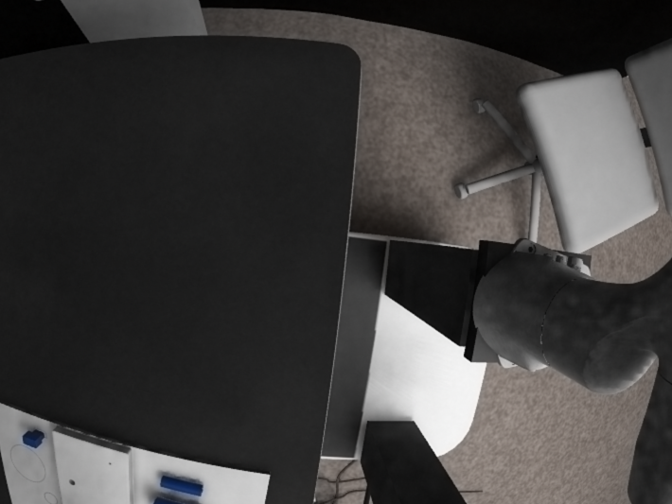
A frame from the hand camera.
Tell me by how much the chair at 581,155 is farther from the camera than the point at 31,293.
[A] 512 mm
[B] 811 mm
[A]
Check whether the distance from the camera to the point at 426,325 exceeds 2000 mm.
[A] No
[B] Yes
[A]
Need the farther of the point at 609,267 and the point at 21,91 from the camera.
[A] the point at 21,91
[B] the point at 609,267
[B]
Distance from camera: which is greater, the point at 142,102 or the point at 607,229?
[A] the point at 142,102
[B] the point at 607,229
[B]
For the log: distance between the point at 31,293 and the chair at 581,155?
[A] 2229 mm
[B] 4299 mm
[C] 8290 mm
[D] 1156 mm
[D]
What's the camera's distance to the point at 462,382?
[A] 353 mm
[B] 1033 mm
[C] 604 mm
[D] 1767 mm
[B]
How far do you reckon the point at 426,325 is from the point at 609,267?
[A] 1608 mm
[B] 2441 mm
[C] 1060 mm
[C]
